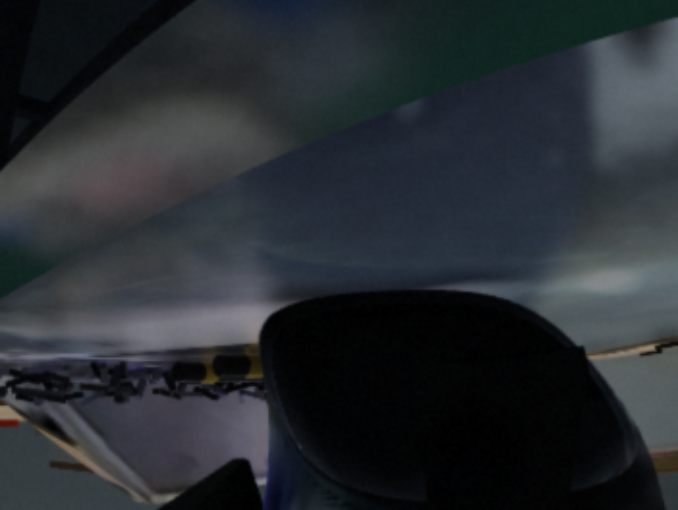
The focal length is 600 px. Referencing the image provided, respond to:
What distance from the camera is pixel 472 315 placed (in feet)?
0.420

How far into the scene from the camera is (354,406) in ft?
0.390

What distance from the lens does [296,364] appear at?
12.4 centimetres

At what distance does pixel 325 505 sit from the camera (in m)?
0.082

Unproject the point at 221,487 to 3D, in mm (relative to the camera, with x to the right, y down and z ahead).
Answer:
(-22, 39, 97)

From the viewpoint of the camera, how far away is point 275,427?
10.6cm

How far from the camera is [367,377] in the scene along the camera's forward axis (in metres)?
0.125

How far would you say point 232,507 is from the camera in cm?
10.1

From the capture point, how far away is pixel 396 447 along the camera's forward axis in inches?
4.33

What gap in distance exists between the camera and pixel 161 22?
0.847 meters
